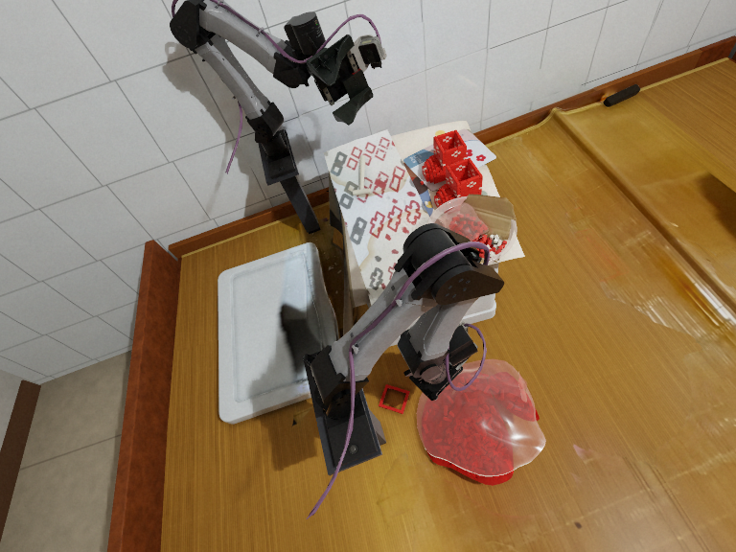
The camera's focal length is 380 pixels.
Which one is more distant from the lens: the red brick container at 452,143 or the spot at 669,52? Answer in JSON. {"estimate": "spot at 669,52"}
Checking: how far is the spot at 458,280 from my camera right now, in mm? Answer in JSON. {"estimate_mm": 452}
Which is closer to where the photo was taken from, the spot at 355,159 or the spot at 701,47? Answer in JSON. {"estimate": "spot at 355,159"}
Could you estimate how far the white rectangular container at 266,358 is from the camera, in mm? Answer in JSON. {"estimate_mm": 1164}
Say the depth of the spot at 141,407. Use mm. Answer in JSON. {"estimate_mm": 1061}
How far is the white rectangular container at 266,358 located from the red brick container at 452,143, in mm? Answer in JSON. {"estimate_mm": 820}
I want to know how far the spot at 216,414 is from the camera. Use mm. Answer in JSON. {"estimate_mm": 1124}
